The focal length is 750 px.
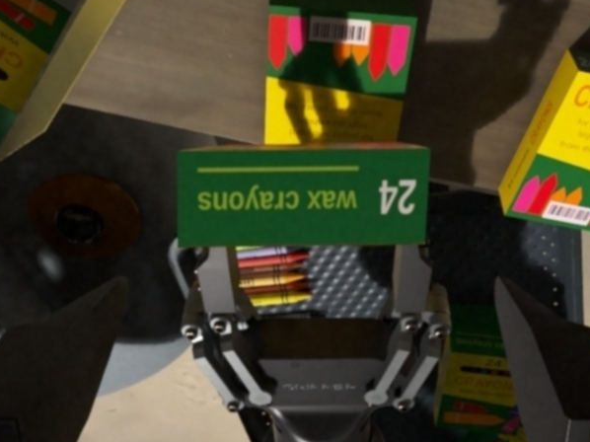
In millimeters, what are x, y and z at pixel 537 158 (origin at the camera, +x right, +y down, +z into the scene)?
(129, -33, 391)

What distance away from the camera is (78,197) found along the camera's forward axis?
0.658 meters

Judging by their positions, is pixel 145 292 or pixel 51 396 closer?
pixel 51 396

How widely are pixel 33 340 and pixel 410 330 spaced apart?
19.6 cm

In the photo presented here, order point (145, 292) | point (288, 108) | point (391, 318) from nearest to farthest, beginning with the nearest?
1. point (391, 318)
2. point (288, 108)
3. point (145, 292)

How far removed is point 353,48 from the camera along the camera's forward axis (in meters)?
0.354

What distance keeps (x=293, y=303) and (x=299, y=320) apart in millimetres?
285

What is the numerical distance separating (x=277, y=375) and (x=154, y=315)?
1.482 feet

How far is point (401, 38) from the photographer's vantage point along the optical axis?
1.147 ft

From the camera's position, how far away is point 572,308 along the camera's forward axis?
1.873ft

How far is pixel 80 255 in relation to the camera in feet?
2.315

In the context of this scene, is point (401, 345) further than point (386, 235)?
Yes

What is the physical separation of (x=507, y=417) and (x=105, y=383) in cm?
45.7

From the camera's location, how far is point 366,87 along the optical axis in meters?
0.368

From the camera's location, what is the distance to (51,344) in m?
0.137

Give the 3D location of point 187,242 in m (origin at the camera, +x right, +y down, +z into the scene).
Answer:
(-0.029, 0.006, 0.208)

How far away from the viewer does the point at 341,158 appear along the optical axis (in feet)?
0.662
